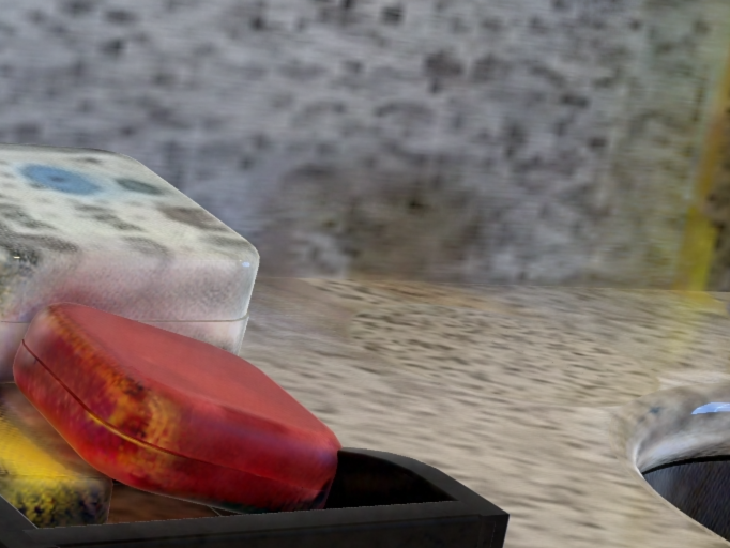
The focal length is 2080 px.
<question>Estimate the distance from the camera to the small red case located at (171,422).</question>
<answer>32.7 centimeters</answer>
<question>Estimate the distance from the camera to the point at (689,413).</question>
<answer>51.9 centimeters</answer>
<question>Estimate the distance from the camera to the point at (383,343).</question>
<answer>51.7 centimeters</answer>
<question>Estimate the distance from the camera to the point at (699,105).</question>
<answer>61.7 centimeters</answer>
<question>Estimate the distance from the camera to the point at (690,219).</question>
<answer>62.8 centimeters</answer>
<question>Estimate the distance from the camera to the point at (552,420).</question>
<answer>47.7 centimeters</answer>
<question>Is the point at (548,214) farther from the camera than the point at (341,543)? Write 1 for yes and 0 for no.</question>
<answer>1</answer>
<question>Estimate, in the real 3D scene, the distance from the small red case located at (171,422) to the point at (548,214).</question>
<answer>29.0 centimeters</answer>
